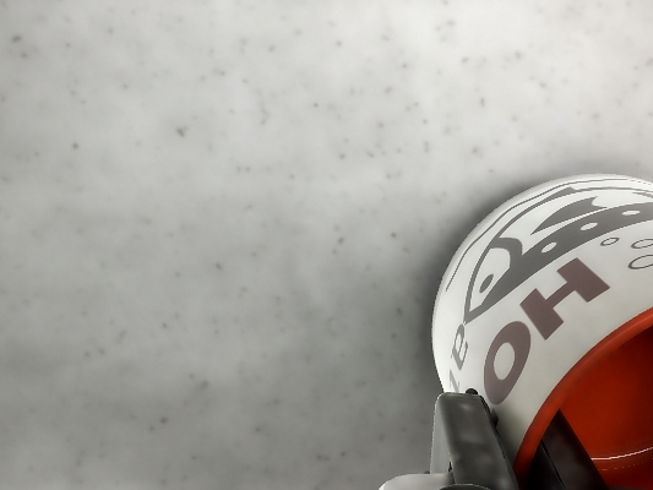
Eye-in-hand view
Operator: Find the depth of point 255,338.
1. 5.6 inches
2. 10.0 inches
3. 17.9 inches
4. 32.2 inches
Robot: 2
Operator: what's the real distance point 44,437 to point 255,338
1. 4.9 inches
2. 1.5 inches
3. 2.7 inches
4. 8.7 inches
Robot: 3
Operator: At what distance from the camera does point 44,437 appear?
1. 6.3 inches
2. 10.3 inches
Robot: 2
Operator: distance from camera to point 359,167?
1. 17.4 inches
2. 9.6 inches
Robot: 2
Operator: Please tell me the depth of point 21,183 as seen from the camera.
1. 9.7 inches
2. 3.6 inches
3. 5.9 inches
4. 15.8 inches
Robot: 1
